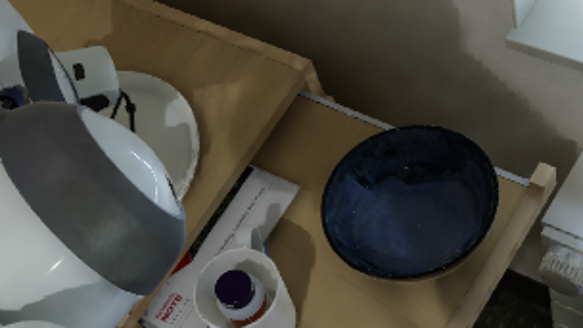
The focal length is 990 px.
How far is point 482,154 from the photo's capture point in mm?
1029

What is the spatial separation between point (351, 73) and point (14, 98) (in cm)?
93.4

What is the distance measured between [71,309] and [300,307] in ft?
2.133

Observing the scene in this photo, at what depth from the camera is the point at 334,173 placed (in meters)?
1.071

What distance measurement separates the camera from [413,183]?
109.8 centimetres

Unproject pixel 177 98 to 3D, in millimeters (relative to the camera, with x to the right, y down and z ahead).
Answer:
(-138, -79, 1200)

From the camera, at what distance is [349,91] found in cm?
144.0

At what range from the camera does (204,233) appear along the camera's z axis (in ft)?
3.748

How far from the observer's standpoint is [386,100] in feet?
4.594

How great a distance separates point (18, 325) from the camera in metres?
0.391

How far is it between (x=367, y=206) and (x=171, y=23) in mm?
382

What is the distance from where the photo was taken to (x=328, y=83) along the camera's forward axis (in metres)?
1.459

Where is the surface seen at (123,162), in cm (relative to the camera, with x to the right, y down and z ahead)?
(-7.5, -0.1, 44.1)

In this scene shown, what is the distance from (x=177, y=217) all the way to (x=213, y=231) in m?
0.682
